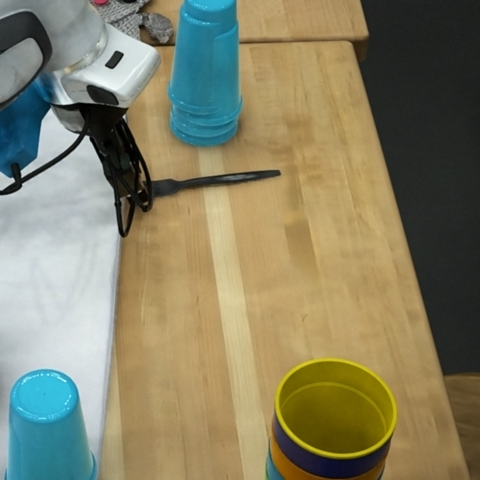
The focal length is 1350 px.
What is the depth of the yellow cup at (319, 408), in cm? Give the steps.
Physical size ≈ 8.8 cm
Opposite edges: (275, 408), (396, 408)
Size in the image = 396 − 275 = 121 px
Depth = focal length × physical size / size in the image = 1350 × 8.8 / 121 = 98.2 cm
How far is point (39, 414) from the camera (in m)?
1.058
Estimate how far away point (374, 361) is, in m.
1.289
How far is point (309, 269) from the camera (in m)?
1.370
